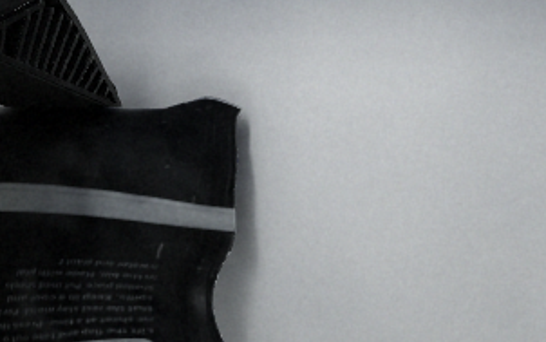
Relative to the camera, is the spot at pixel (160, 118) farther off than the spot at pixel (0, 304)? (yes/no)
yes
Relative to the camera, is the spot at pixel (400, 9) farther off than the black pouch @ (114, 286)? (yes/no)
yes
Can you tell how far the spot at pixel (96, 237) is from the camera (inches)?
6.4in
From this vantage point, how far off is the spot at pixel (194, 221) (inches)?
6.8in
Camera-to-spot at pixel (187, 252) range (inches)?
6.7in
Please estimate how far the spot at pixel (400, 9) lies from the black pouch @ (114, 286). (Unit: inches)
4.6in
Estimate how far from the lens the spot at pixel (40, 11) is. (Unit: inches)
5.9in
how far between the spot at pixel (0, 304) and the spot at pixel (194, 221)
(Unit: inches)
1.9in
